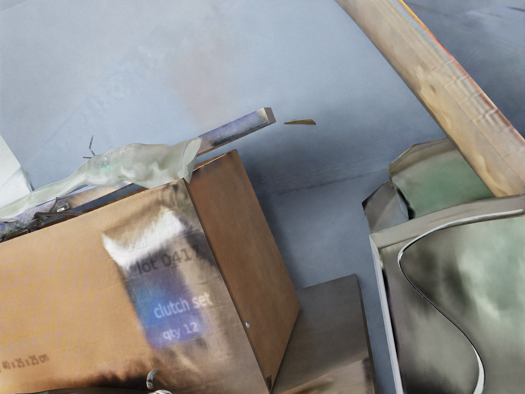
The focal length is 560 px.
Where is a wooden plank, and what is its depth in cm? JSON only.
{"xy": [469, 113], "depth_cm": 62.9}
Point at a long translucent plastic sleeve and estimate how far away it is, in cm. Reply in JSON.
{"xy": [145, 170], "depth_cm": 70.9}
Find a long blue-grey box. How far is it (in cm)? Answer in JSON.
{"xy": [242, 128], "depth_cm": 75.4}
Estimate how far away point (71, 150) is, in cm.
96.3
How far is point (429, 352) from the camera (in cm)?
47.4
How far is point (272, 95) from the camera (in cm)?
90.7
